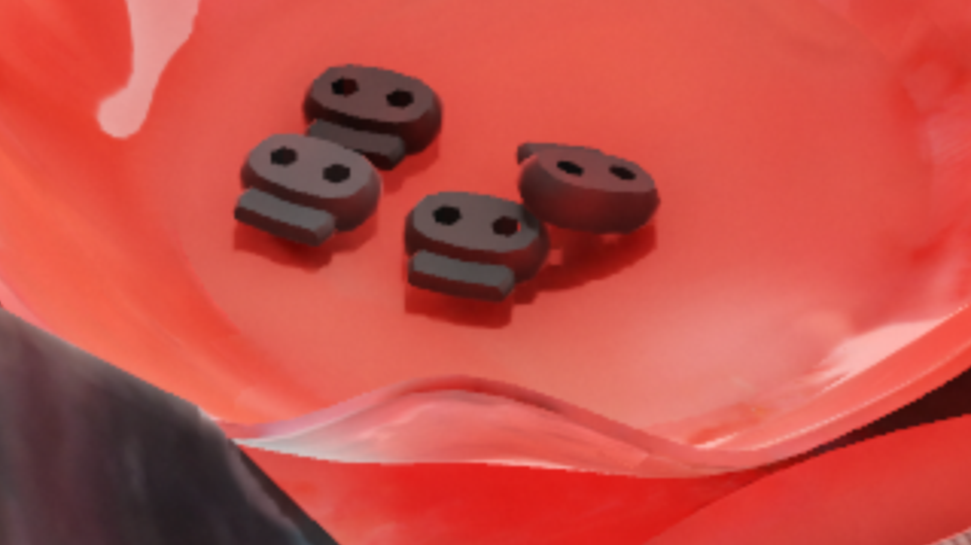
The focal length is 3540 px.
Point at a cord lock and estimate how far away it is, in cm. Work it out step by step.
Position in the image: (573, 202)
Edges: (514, 180), (659, 198)
Apparent size = √((659 − 514)² + (198 − 180)²) = 146 px
Real size ≈ 2.2 cm
Distance from the camera = focal length × real size ÷ apparent size = 3540 × 2.2 ÷ 146 = 53.3 cm
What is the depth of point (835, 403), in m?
0.469
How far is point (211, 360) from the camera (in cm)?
49.5
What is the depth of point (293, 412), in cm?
49.1
